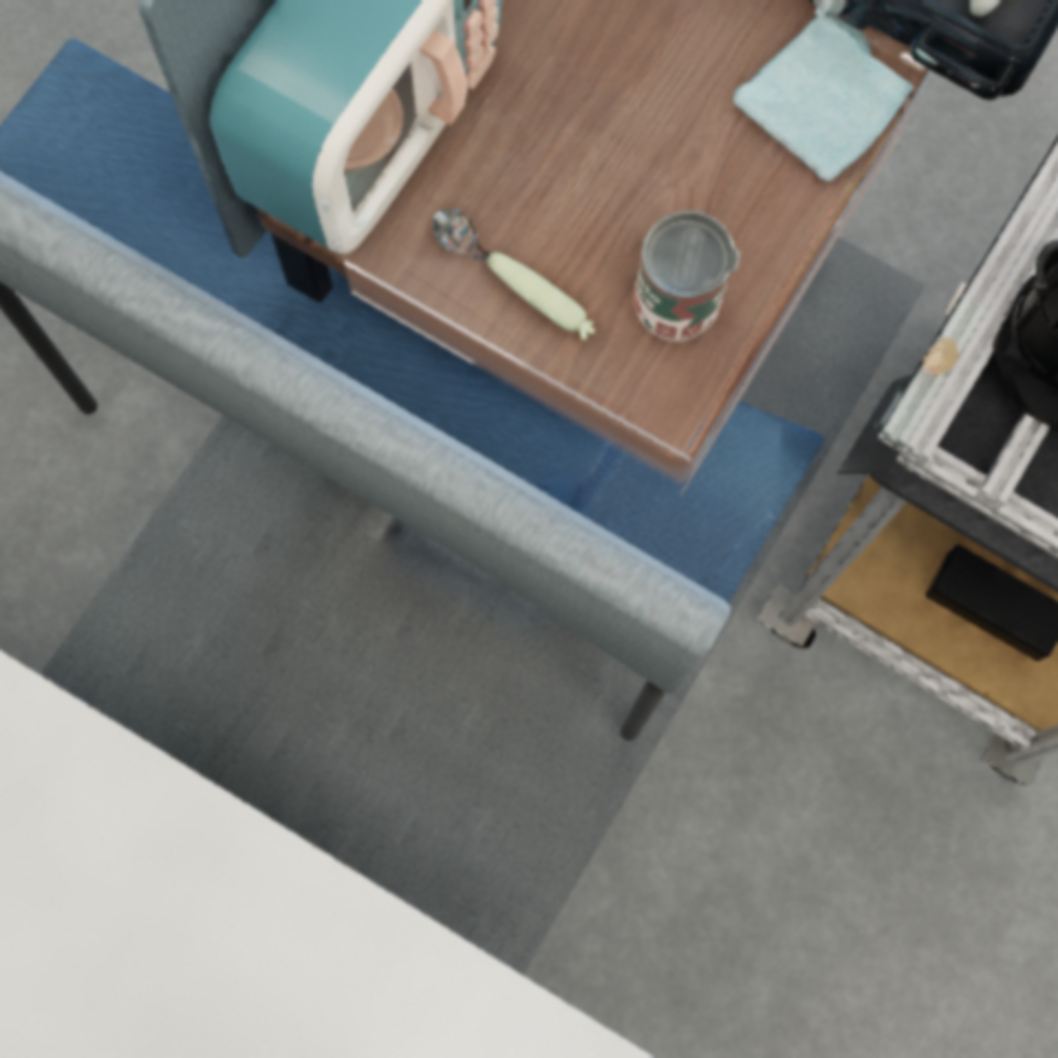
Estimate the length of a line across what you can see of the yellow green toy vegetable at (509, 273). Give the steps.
Actual size ≈ 14.8 cm
Edges: (435, 216), (588, 335)
Size in the image = sqrt((588 - 435)^2 + (335 - 216)^2) = 194 px
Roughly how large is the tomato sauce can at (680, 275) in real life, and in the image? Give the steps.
Actual size ≈ 9.9 cm
Edges: (656, 334), (707, 215)
Size in the image = sqrt((707 - 656)^2 + (334 - 215)^2) = 129 px
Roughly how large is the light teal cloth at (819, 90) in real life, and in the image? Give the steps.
Actual size ≈ 10.4 cm
Edges: (781, 50), (870, 144)
Size in the image = sqrt((870 - 781)^2 + (144 - 50)^2) = 129 px
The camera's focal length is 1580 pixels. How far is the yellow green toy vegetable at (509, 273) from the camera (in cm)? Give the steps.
Distance = focal length * actual size / size in the image = 1580 * 14.8 / 194 = 120.5 cm
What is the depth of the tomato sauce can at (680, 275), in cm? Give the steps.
Distance = focal length * actual size / size in the image = 1580 * 9.9 / 129 = 121.3 cm
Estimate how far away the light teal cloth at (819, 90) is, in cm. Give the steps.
Distance = focal length * actual size / size in the image = 1580 * 10.4 / 129 = 127.4 cm
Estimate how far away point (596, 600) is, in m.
1.007
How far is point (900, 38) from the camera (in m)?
1.254
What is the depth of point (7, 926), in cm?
102.8
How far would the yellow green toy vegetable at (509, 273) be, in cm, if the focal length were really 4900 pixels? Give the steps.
Distance = focal length * actual size / size in the image = 4900 * 14.8 / 194 = 373.8 cm
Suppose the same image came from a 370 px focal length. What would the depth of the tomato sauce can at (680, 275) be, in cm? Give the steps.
Distance = focal length * actual size / size in the image = 370 * 9.9 / 129 = 28.4 cm
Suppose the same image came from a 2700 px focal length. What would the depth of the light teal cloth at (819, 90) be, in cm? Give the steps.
Distance = focal length * actual size / size in the image = 2700 * 10.4 / 129 = 217.7 cm
